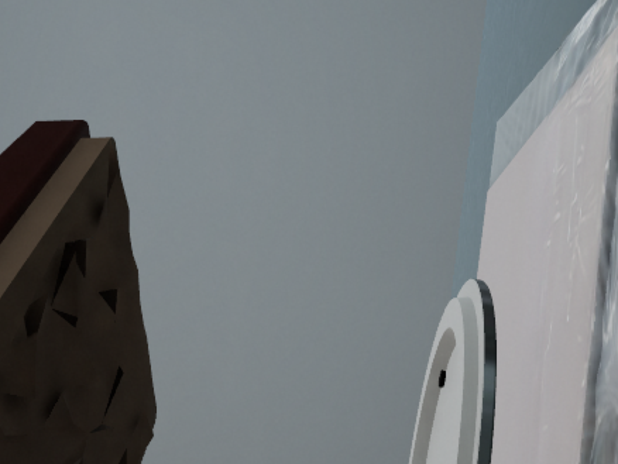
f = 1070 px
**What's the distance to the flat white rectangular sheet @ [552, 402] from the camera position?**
The flat white rectangular sheet @ [552, 402] sits about 49.9 cm away.

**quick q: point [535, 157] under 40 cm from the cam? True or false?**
False.

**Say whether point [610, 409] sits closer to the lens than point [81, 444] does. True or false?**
False.

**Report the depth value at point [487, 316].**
About 20.3 cm from the camera.

